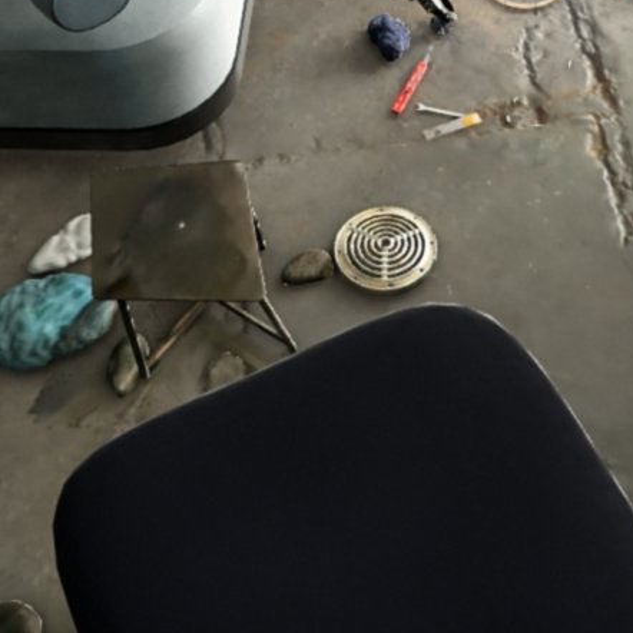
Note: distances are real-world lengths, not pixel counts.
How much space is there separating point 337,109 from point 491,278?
39.6 centimetres

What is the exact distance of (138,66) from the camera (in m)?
1.680

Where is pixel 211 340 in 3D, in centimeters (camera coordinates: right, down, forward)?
(-14.7, 3.3, 170.4)

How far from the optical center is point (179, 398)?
5.432ft

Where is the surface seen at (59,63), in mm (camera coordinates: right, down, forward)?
(-352, -346, 1680)

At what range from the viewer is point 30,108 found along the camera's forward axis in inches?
69.12

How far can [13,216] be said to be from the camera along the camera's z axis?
184.7 cm

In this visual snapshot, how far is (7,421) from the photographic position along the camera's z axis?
1.657m

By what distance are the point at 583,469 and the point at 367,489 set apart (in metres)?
0.186

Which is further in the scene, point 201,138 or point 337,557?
point 201,138

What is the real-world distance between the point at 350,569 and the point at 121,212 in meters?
0.764

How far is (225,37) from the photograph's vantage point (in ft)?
5.828

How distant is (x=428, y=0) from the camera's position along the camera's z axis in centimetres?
166.5

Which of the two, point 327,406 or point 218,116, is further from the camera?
point 218,116

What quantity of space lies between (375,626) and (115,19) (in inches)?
39.68

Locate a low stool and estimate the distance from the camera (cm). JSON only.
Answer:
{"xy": [172, 245], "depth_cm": 157.8}

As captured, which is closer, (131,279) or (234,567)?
(234,567)

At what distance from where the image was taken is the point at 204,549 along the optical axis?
3.330 ft

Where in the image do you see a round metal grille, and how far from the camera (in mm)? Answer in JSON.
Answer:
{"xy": [403, 287], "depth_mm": 1701}
